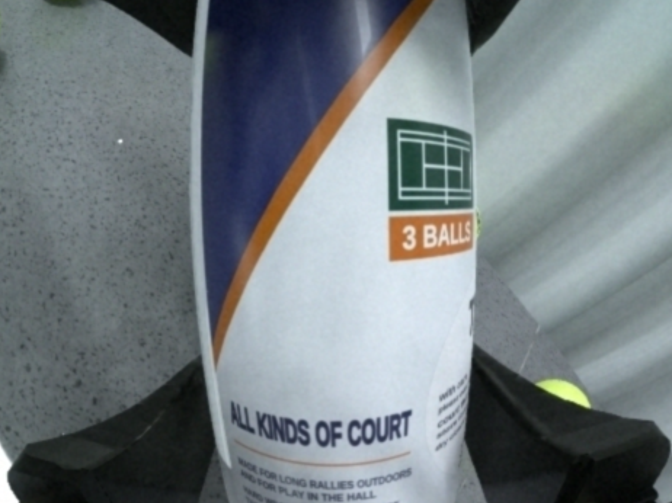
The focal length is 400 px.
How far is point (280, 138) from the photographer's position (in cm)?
6.8

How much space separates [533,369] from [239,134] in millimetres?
373

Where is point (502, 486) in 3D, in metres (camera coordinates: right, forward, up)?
(0.039, 0.078, -0.057)

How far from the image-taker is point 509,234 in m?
0.40

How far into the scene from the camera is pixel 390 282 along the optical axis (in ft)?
0.23

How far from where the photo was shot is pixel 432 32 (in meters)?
0.07

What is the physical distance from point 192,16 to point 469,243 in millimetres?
94

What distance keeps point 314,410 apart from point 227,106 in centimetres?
6.1

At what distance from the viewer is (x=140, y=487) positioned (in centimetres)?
6.5

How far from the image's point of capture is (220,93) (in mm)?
72

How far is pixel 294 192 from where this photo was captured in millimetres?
68

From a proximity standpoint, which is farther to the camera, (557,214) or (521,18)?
(557,214)

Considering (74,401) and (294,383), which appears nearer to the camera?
(294,383)

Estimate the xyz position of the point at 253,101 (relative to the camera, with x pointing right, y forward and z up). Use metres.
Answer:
(-0.015, 0.069, 0.027)

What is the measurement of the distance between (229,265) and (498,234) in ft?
1.26

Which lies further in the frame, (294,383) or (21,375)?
(21,375)

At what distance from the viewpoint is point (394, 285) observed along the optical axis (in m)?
0.07

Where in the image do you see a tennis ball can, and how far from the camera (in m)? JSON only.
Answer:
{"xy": [380, 42], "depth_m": 0.066}
